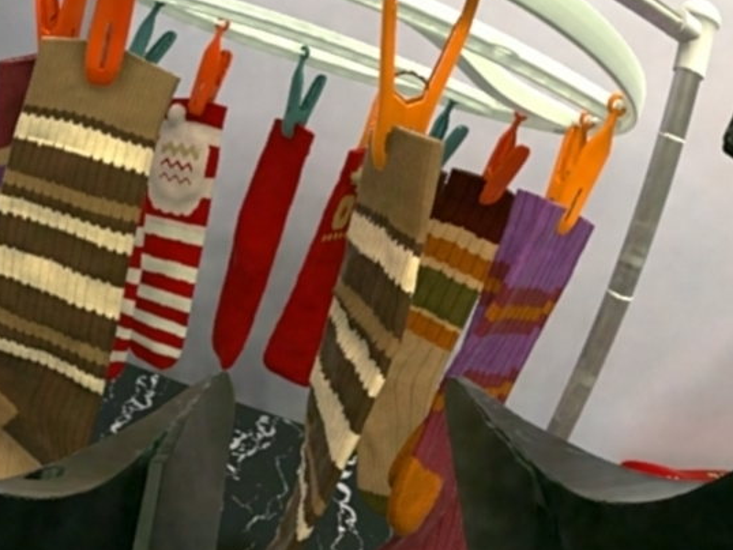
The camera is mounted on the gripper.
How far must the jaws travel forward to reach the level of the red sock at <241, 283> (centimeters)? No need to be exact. 27 cm
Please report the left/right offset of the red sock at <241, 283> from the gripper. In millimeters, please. left: 94 mm
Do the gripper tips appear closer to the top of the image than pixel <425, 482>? yes
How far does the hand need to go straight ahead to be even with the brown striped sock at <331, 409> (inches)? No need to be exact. 1 in
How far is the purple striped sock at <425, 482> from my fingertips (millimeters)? 188 mm
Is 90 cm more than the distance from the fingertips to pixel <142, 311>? yes
